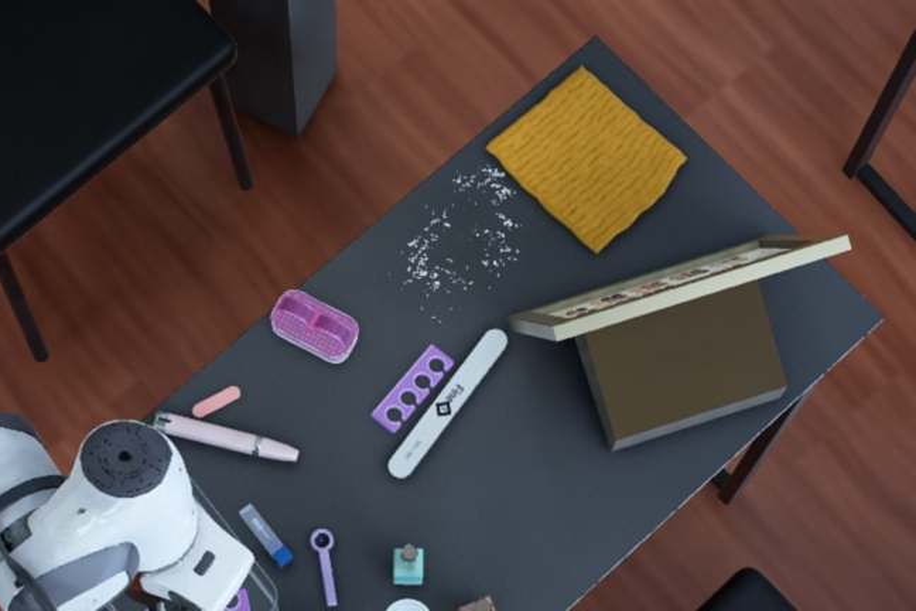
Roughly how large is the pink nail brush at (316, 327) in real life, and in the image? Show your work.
Actual size ≈ 8.4 cm
Edge pixels: (275, 306), (353, 346)
Size in pixels = sqrt((353 - 275)^2 + (346 - 306)^2) = 88 px
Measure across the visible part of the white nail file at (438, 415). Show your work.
Actual size ≈ 17.7 cm
Edge pixels: (392, 476), (503, 331)
Size in pixels = sqrt((503 - 392)^2 + (476 - 331)^2) = 183 px
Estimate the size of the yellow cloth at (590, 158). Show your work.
Actual size ≈ 15.2 cm
Edge pixels: (535, 106), (645, 210)
Size in pixels = sqrt((645 - 535)^2 + (210 - 106)^2) = 151 px
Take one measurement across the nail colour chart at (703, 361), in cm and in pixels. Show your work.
Actual size ≈ 15.4 cm
Edge pixels: (673, 264), (720, 416)
Size in pixels = sqrt((720 - 673)^2 + (416 - 264)^2) = 159 px
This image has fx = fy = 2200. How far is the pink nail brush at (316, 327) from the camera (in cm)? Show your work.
Distance = focal length * actual size / size in pixels = 2200 * 8.4 / 88 = 210.0 cm
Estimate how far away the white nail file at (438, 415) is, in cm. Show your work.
Distance = focal length * actual size / size in pixels = 2200 * 17.7 / 183 = 212.8 cm
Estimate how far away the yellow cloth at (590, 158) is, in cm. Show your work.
Distance = focal length * actual size / size in pixels = 2200 * 15.2 / 151 = 221.5 cm
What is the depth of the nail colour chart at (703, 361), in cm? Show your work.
Distance = focal length * actual size / size in pixels = 2200 * 15.4 / 159 = 213.1 cm
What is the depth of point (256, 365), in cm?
210.0
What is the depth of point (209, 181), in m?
2.951
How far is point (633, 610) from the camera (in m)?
2.773
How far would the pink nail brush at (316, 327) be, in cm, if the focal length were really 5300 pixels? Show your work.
Distance = focal length * actual size / size in pixels = 5300 * 8.4 / 88 = 505.9 cm
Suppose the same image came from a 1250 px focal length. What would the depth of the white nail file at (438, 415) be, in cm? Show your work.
Distance = focal length * actual size / size in pixels = 1250 * 17.7 / 183 = 120.9 cm
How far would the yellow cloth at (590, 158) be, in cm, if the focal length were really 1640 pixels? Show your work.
Distance = focal length * actual size / size in pixels = 1640 * 15.2 / 151 = 165.1 cm
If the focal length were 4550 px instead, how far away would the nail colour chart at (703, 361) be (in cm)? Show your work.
Distance = focal length * actual size / size in pixels = 4550 * 15.4 / 159 = 440.7 cm
